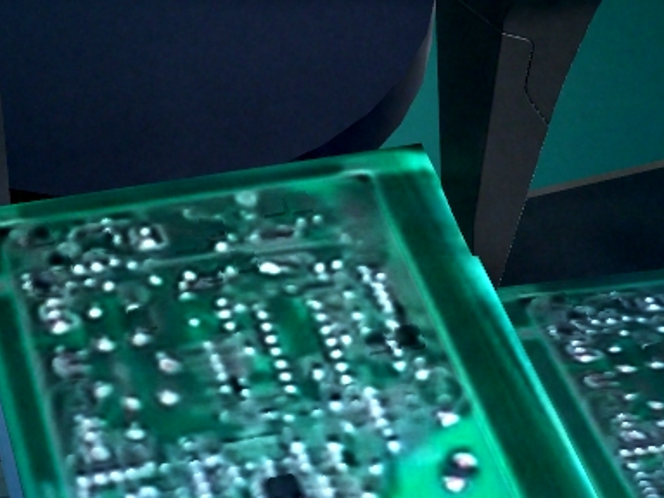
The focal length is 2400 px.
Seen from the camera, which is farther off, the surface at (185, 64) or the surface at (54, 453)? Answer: the surface at (185, 64)
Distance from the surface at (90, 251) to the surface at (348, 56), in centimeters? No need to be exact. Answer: approx. 65 centimeters
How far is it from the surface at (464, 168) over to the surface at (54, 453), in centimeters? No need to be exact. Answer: approx. 9 centimeters
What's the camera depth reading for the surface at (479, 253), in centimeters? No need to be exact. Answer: approx. 40 centimeters
